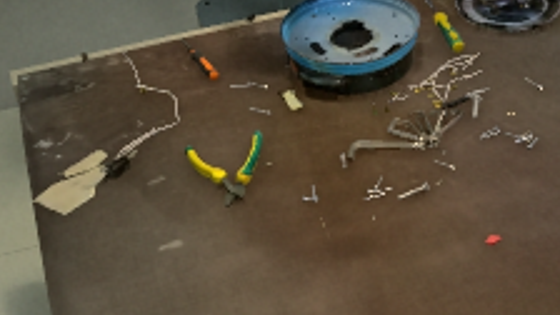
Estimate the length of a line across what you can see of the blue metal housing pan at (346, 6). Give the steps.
Actual span ≈ 23.6 cm
Edges: (280, 31), (416, 31)
Span in pixels = 416 − 280 = 136 px
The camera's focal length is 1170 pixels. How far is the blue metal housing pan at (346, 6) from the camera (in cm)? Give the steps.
Depth = focal length × actual span / span in pixels = 1170 × 23.6 / 136 = 203.0 cm
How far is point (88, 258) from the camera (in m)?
1.66
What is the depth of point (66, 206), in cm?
175.4
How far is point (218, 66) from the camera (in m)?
2.06
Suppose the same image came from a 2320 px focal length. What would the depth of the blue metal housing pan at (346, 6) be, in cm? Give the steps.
Depth = focal length × actual span / span in pixels = 2320 × 23.6 / 136 = 402.6 cm
